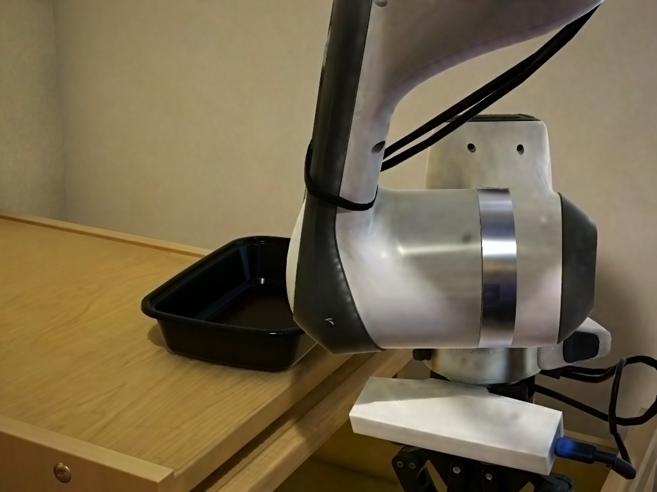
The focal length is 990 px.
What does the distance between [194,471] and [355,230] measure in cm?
22.2

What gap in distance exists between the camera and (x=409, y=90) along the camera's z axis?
47.3cm

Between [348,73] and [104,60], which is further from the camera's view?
[104,60]

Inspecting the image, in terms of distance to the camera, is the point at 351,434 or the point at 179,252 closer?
the point at 351,434

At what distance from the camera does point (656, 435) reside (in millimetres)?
836

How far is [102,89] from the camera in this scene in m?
1.20

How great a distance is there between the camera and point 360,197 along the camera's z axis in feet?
1.71

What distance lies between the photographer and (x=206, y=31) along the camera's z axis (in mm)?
1095

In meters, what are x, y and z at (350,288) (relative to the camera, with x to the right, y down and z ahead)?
(0.012, 0.024, 0.551)

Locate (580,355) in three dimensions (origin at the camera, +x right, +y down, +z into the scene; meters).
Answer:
(0.177, 0.077, 0.692)

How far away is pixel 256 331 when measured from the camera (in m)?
0.74

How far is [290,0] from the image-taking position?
1.03 metres

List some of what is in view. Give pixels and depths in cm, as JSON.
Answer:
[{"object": "black container", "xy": [251, 302], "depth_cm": 90.5}]

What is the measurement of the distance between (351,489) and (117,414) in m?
0.32

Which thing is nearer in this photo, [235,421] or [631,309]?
[235,421]

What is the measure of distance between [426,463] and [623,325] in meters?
0.29

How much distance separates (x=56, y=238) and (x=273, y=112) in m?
0.28

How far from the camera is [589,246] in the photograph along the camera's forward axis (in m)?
0.56
